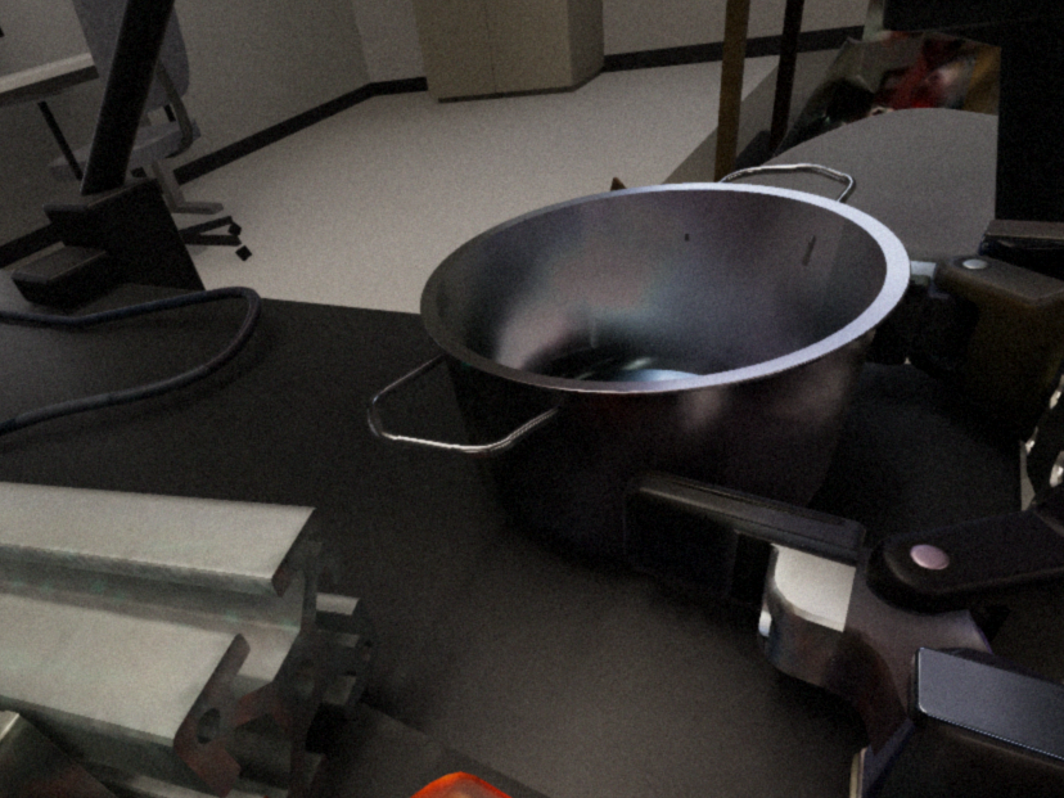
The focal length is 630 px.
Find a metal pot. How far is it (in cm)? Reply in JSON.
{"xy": [573, 316], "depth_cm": 18.7}
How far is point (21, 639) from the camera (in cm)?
9.1
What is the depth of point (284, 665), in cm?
9.4
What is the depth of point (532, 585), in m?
0.143
